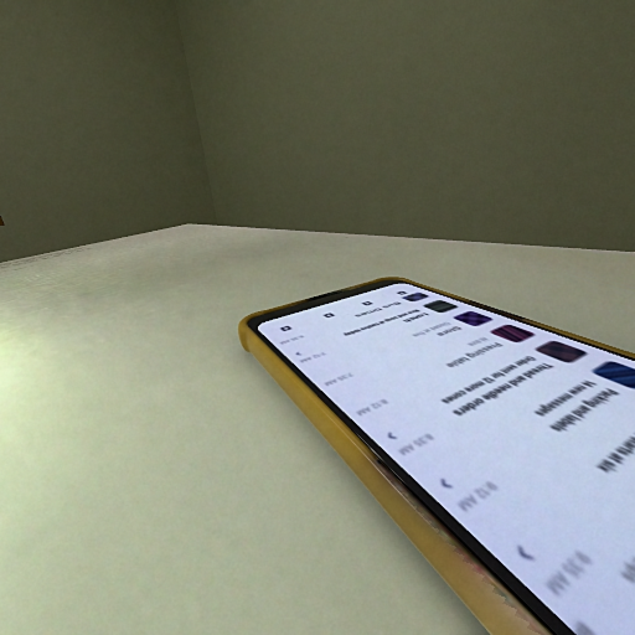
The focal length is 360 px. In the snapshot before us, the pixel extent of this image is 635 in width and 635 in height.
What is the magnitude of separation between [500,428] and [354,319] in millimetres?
61

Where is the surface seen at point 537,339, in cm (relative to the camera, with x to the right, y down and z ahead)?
(6.2, 0.6, 10.0)

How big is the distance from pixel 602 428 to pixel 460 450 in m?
0.028

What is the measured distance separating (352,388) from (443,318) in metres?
0.049

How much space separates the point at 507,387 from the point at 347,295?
74 mm

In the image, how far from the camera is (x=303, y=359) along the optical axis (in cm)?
10.0

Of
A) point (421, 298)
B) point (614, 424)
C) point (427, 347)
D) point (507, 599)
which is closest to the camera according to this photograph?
point (507, 599)

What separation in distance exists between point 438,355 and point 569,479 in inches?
1.67

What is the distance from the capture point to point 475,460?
0.207ft

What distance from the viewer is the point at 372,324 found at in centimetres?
11.7

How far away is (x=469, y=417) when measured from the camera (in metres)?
0.073

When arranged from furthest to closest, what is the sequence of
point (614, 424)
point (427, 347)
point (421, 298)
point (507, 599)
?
1. point (421, 298)
2. point (427, 347)
3. point (614, 424)
4. point (507, 599)

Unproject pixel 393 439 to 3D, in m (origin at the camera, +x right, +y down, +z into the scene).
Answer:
(0.015, 0.024, 0.069)

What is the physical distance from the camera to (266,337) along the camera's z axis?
0.115 m

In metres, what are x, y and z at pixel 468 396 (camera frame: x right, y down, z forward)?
(0.034, 0.018, 0.079)

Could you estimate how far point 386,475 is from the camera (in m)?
0.061

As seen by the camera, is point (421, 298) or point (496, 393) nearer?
point (496, 393)

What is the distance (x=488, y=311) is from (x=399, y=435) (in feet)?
0.224

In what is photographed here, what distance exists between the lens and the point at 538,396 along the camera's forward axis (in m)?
0.078

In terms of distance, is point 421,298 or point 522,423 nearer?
point 522,423

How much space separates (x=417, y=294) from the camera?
13.8 cm

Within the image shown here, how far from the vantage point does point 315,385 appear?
8.8 cm
